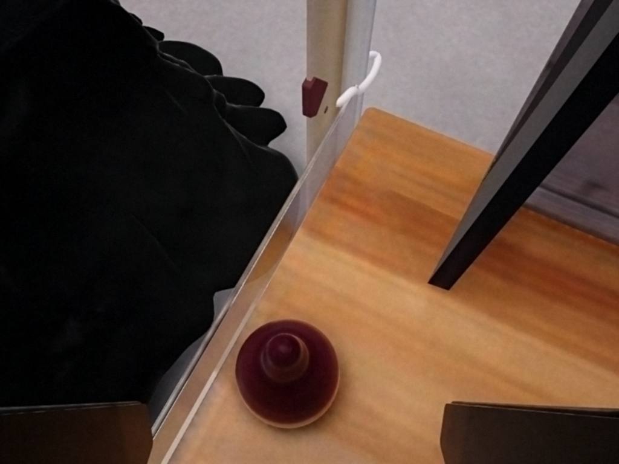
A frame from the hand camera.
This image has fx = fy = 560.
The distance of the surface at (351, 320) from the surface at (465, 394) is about 1.7 inches.
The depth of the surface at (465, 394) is 6.9 inches.
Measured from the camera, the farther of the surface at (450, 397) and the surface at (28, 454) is the surface at (450, 397).
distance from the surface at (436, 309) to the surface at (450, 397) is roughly 1.1 inches
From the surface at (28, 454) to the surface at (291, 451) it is 4.4 inches.
